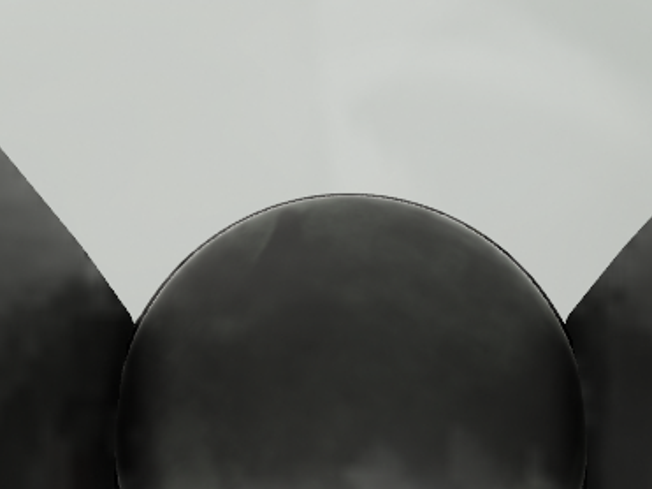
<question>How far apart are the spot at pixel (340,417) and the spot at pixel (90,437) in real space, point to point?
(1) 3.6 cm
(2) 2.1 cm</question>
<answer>(2)</answer>
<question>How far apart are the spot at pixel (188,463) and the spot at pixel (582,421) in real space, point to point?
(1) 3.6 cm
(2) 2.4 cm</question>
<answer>(1)</answer>
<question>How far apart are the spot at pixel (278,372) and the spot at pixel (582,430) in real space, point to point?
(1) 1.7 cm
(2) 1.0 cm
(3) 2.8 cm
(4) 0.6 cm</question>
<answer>(3)</answer>
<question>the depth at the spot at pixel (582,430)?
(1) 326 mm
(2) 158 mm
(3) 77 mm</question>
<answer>(3)</answer>
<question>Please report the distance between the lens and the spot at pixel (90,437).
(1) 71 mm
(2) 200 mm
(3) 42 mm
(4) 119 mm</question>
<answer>(1)</answer>
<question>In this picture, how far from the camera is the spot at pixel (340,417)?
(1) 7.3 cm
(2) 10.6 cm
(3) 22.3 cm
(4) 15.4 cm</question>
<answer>(1)</answer>
